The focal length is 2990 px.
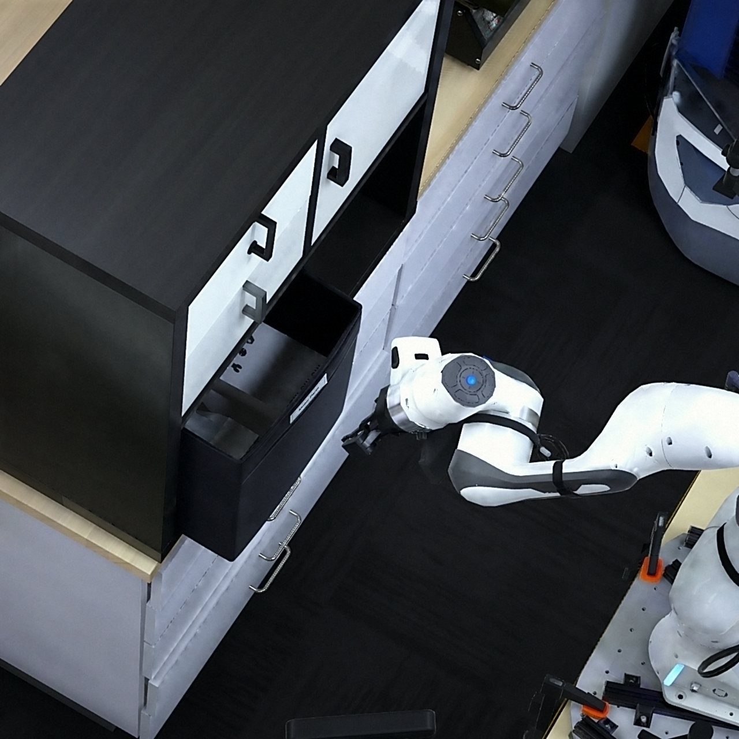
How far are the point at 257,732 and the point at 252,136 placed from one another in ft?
5.371

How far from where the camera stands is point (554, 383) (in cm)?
574.5

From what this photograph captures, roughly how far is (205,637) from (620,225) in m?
1.364

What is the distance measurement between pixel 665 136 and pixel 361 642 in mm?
1137

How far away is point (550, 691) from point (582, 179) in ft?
5.943

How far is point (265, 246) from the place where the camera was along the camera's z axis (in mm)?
4044

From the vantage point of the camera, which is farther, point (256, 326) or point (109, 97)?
point (256, 326)

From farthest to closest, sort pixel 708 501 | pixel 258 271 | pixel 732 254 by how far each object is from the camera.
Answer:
pixel 732 254 > pixel 708 501 > pixel 258 271

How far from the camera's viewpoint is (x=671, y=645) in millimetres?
4331

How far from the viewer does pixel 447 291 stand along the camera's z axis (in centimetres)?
556.6

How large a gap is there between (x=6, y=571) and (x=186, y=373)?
92.2 centimetres

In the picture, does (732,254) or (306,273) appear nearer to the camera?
(306,273)

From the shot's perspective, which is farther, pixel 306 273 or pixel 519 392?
pixel 306 273

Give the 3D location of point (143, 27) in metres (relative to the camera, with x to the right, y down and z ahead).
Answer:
(-0.309, -0.468, 4.088)

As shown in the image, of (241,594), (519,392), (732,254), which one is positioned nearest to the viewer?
(519,392)

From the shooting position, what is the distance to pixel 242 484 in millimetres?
4289

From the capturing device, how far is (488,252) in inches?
231.51

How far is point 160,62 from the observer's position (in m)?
4.062

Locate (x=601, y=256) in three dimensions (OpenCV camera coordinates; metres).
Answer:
(0.459, -0.223, 5.897)

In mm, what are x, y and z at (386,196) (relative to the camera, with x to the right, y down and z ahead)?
(27, -279, 4813)

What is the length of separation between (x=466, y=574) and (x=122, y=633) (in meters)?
0.896

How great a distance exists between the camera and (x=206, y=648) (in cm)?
521.2

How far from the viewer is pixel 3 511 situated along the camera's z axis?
471.8 centimetres
